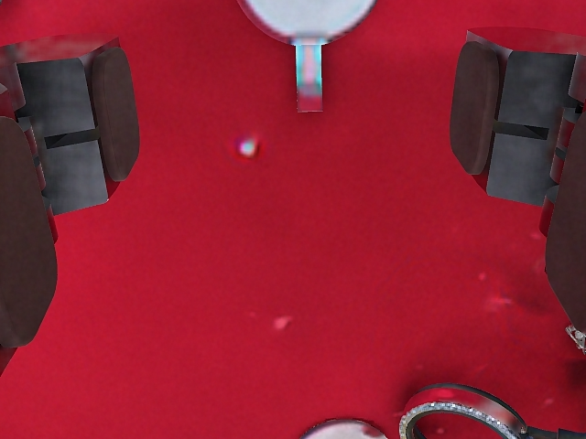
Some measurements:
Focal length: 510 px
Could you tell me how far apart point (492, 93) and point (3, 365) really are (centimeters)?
10.5 centimeters

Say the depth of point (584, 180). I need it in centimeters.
7.2 centimeters

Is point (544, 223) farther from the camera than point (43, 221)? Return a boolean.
true

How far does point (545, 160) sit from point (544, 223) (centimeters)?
1.5 centimeters

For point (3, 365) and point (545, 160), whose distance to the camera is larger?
point (545, 160)

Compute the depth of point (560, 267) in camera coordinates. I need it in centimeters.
7.9 centimeters

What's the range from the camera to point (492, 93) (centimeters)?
11.3 centimeters

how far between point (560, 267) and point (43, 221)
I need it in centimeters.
8.1 centimeters

